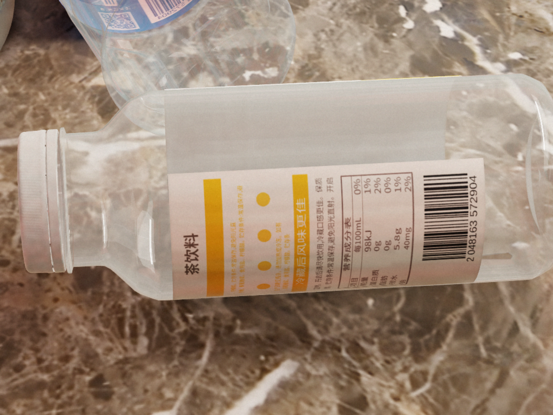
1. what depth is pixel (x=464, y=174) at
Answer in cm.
roughly 46.1 centimetres
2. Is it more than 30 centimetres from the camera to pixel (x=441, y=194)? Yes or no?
yes
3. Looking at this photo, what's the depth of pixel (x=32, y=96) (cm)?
roughly 57.4 centimetres
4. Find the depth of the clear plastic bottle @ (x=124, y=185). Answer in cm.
roughly 45.9 centimetres
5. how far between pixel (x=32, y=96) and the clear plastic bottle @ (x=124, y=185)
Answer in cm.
roughly 12.6 centimetres
